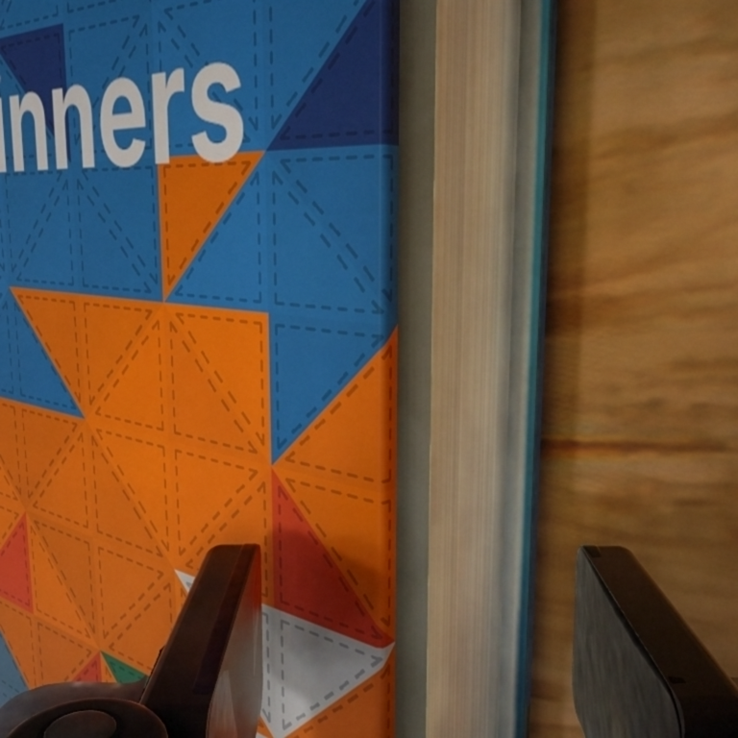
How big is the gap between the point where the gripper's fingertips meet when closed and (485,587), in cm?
3.7

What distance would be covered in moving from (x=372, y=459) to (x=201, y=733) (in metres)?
0.04

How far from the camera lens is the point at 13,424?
0.15 meters

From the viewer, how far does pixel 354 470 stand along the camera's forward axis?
100 mm

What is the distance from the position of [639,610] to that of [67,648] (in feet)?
0.34

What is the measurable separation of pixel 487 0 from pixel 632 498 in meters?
0.08

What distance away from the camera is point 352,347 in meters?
0.10

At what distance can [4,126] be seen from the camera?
137mm

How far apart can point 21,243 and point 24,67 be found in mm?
27

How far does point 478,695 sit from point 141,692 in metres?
0.08

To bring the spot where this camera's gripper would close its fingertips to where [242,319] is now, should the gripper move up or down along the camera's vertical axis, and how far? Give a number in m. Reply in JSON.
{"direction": "up", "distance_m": 0.037}

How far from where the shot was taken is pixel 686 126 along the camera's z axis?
12.2 centimetres

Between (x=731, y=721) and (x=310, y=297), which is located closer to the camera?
(x=731, y=721)

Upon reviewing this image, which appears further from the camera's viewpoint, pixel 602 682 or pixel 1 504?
pixel 1 504

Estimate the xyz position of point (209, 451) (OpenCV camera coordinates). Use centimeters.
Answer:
(-2.2, 1.1, 11.6)

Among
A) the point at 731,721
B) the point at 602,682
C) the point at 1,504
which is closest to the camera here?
the point at 731,721

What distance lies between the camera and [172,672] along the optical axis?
74 mm

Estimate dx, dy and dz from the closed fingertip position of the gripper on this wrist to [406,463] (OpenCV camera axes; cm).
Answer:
(-0.1, -1.8, 1.2)

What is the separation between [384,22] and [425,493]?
0.06m

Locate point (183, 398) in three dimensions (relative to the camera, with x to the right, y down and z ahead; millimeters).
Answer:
(-26, 4, 118)

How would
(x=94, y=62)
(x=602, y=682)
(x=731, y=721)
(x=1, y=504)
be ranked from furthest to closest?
(x=1, y=504) → (x=94, y=62) → (x=602, y=682) → (x=731, y=721)

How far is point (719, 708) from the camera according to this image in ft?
0.23

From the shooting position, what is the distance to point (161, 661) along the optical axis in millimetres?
77

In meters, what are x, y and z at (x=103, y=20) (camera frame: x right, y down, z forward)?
(-0.037, -0.048, 0.117)

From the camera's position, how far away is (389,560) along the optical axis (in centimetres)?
10.1

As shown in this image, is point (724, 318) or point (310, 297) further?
point (724, 318)

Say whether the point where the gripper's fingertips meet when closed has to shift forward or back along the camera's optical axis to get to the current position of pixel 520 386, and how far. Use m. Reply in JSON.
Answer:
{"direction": "forward", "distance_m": 0.030}
